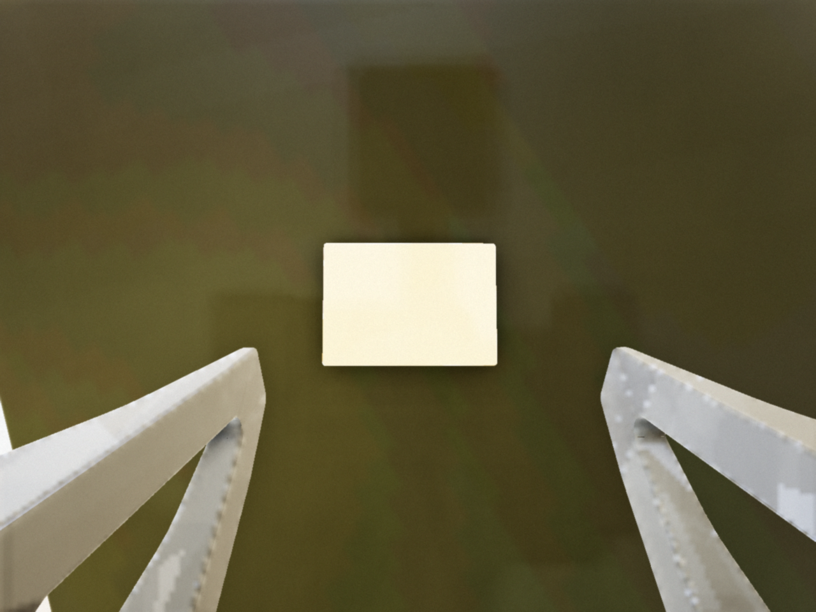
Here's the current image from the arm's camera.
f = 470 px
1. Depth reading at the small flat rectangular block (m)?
0.130 m
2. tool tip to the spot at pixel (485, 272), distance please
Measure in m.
0.042 m
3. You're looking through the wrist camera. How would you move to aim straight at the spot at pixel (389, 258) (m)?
0.011 m left; 0.008 m up
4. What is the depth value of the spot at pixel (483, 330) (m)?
0.131 m
